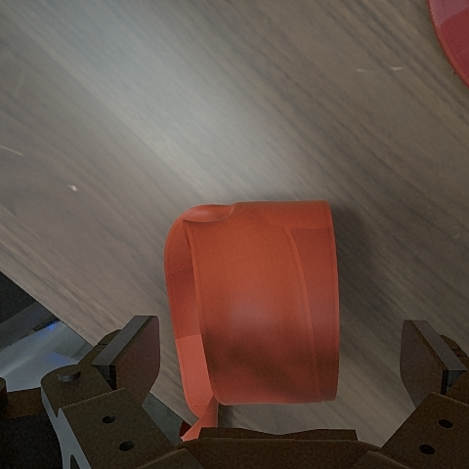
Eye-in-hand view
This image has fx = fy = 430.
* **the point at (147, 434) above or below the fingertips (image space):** below
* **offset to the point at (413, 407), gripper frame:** 3.1 inches right, then 3.3 inches down, then 3.5 inches forward
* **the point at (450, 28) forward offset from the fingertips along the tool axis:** 2.9 inches
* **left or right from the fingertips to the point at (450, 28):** right
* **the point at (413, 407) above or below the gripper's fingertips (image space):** below
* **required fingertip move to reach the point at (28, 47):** 4.9 inches left, then 4.5 inches up, then 3.4 inches forward
